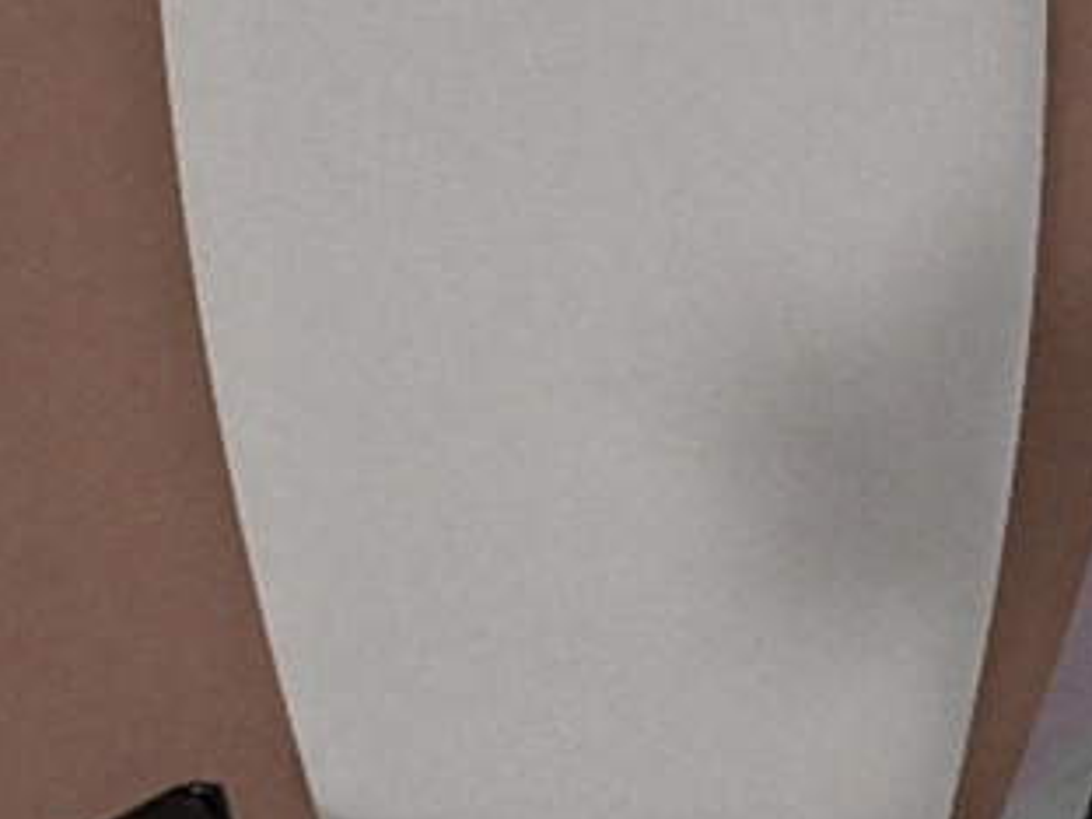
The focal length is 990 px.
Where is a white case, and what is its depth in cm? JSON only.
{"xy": [589, 292], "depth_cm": 6.9}
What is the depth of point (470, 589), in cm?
7.8
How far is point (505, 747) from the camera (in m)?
0.085
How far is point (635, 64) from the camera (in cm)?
6.3
